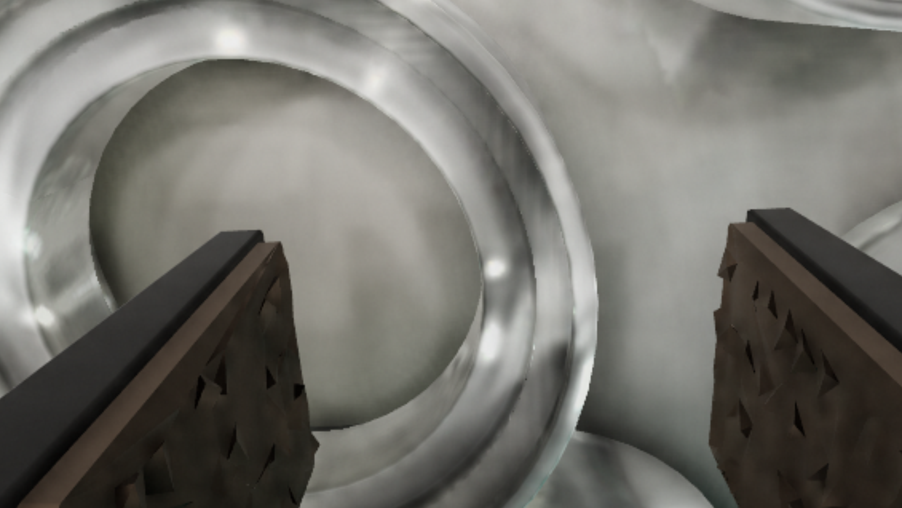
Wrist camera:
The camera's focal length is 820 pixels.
Prompt: In the robot's wrist image, does the tool tip move up or down to aim at the point at (48, 131)? Answer in a sentence.
Response: For the jaws to point directly at the point at (48, 131), the camera frame direction is up.

Prompt: How far from the tips of my gripper is the point at (321, 34)? Tell me briefly.
Response: The point at (321, 34) sits 36mm from the gripper's fingertips.

Prompt: How far is it, along the gripper's heading, from the fingertips to the point at (48, 131)? Answer in a sentence.
Response: The fingertips would draw level with the point at (48, 131) after a forward move of 11mm.

Prompt: How far should the hand move laterally to line up with the point at (48, 131)? Answer in a sentence.
Response: The sideways correction needed to align the end effector with the point at (48, 131) is 47mm left.

